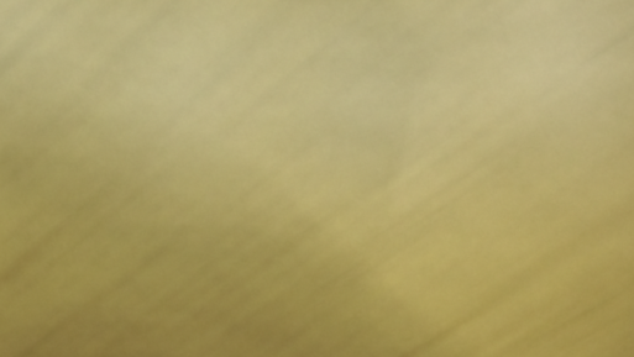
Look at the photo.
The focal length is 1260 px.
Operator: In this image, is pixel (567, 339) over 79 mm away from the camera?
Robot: Yes
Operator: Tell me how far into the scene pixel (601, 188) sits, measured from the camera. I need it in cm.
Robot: 12.7 cm or so.
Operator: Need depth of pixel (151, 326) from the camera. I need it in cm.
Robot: It's 13.9 cm away.
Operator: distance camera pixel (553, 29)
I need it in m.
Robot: That's 0.115 m.
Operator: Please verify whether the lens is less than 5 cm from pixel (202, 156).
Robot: No
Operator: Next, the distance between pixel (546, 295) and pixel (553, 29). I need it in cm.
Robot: Looks like 3.3 cm.
